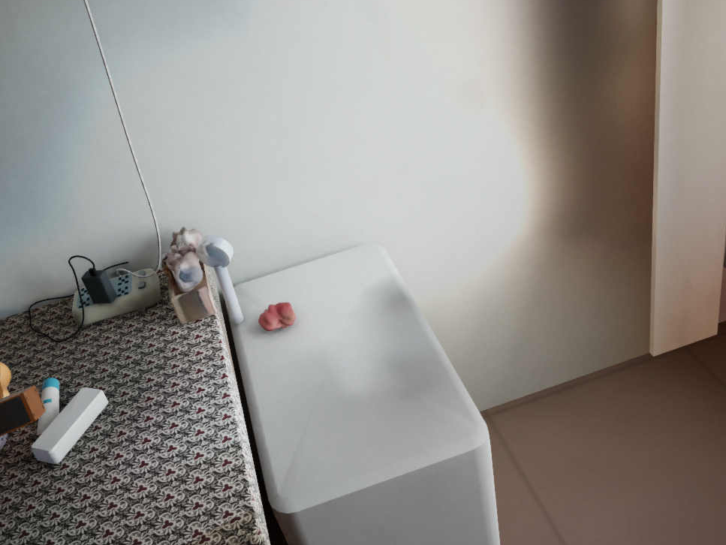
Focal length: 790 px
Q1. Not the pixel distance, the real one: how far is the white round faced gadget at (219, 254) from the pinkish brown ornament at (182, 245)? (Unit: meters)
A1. ~0.09 m

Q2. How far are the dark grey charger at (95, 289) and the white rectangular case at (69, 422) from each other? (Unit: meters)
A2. ~0.32 m

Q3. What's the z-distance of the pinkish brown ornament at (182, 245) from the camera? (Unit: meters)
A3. ~1.54 m

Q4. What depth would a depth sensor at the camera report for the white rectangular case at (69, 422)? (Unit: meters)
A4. ~1.28 m

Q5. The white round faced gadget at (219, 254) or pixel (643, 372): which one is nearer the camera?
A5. the white round faced gadget at (219, 254)

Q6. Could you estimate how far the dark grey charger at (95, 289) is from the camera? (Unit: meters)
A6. ~1.52 m

